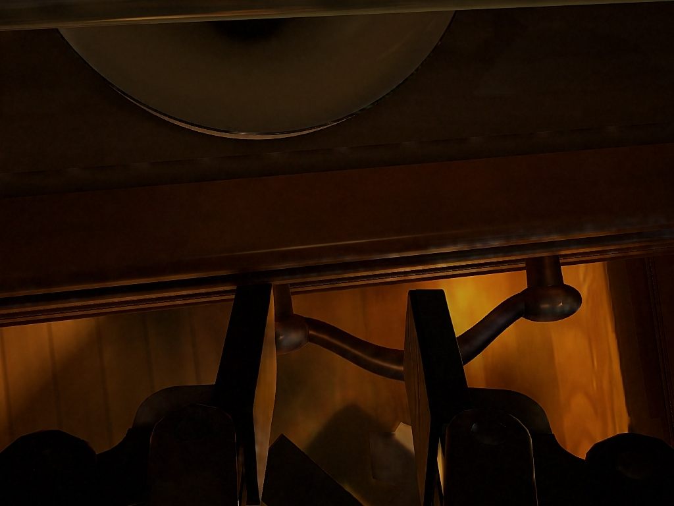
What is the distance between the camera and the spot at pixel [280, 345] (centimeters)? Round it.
19
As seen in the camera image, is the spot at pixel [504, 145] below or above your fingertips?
above
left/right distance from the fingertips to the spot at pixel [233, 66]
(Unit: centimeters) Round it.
4 left
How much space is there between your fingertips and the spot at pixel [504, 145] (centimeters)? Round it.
5
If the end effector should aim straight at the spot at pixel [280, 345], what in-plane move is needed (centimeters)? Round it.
1 left and 3 down
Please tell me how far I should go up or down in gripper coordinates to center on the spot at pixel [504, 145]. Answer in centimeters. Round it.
3 up
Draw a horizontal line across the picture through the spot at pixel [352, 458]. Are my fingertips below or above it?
above
